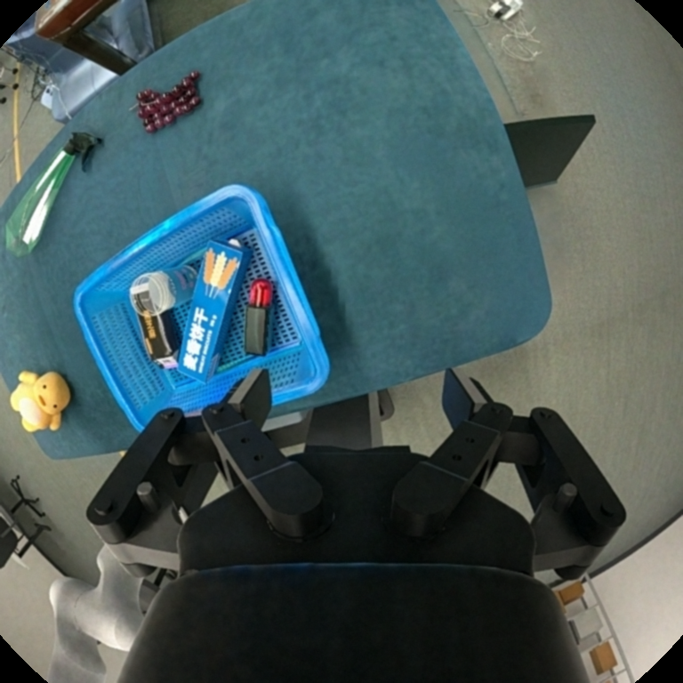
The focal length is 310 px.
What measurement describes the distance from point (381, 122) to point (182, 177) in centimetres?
30.3

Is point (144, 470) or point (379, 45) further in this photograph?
point (379, 45)

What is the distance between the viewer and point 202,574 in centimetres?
2.8

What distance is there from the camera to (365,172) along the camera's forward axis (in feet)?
1.236

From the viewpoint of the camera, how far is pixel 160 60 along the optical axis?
1.004 ft

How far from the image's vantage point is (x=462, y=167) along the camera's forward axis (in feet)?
1.199

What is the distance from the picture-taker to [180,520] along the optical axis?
70 mm

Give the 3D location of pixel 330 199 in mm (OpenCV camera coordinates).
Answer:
(-15, -193, 392)

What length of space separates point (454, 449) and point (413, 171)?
40.2 cm

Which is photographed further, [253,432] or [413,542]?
[253,432]

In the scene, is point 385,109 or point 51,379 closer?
point 385,109

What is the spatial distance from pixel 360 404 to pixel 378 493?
0.641 meters

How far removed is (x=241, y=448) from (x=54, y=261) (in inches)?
27.20

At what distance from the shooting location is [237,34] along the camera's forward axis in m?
0.297

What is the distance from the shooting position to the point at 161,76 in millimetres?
319

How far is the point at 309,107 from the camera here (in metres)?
0.346

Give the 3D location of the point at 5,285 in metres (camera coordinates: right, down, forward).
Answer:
(-0.861, -0.145, 0.448)
